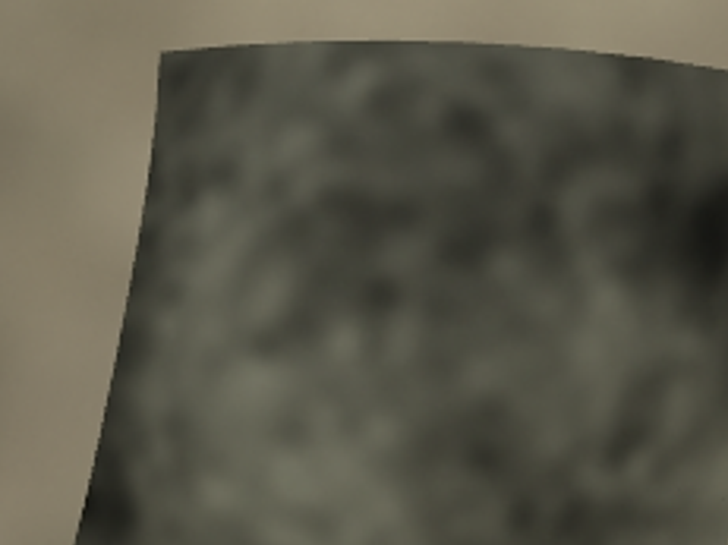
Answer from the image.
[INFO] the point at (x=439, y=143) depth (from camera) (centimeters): 10.2
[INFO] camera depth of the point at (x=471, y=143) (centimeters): 10.1
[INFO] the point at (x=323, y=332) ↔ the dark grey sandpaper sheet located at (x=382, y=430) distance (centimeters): 0.9
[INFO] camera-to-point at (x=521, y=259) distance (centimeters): 10.0
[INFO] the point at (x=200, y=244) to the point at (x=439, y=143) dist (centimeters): 2.1
